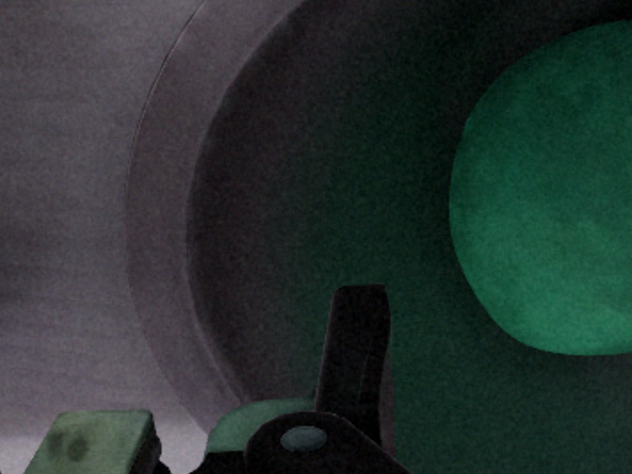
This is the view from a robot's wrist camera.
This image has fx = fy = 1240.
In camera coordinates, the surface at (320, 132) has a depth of 26 centimetres.
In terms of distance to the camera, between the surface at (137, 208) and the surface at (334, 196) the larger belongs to the surface at (334, 196).
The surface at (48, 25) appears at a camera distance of 20 centimetres.
